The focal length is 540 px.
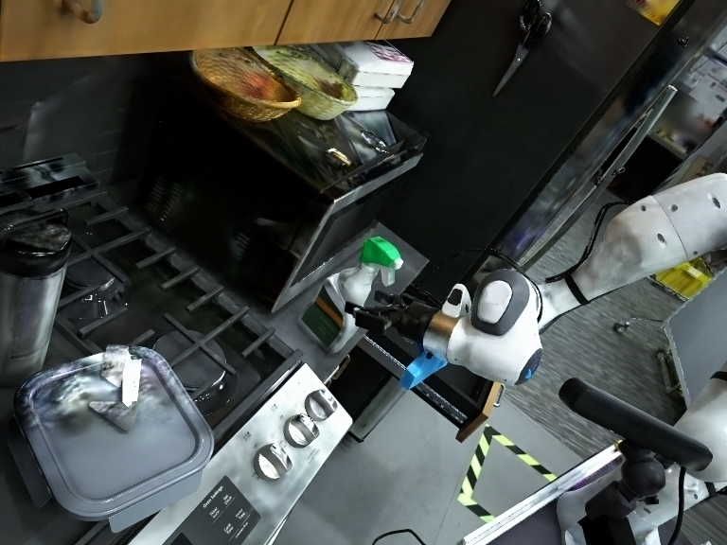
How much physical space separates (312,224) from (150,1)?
482mm

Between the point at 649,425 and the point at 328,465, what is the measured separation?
1.561 meters

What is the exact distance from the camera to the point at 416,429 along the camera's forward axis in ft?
7.502

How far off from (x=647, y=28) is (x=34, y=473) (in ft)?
4.323

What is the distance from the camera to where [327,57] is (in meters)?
1.188

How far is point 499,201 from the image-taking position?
4.645 ft

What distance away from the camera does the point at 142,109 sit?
1077 mm

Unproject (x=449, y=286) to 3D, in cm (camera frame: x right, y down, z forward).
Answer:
(25.0, 4.0, 157.5)

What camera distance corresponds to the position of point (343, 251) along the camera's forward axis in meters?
1.250

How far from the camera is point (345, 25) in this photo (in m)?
0.891

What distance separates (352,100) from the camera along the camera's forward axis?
3.723ft

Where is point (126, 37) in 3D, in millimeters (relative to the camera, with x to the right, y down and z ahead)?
(-227, -226, 518)

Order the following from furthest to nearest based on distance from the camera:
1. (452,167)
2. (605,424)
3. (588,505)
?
(452,167), (588,505), (605,424)

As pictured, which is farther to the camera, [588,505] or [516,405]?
[516,405]

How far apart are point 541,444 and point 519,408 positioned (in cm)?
20.1

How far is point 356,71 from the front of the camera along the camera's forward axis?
1.148 metres

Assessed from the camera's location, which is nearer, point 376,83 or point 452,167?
point 376,83
